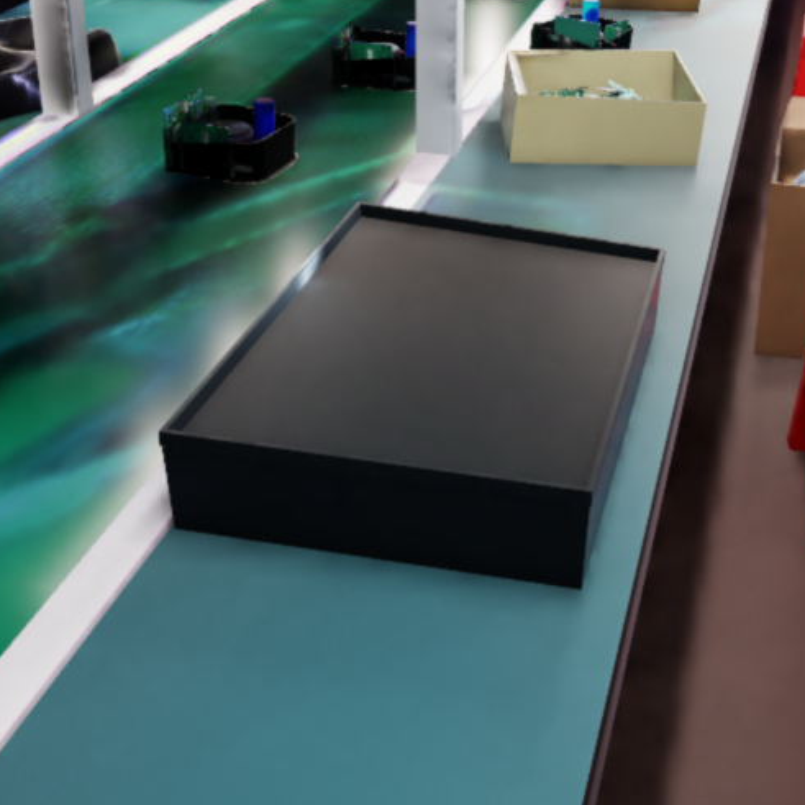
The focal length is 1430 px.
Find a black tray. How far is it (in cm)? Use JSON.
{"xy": [356, 436], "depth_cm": 95.0}
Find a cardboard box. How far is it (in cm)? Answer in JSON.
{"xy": [668, 130], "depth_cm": 160.7}
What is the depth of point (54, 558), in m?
0.926
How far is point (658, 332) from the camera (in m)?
1.249
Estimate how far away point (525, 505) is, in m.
0.894
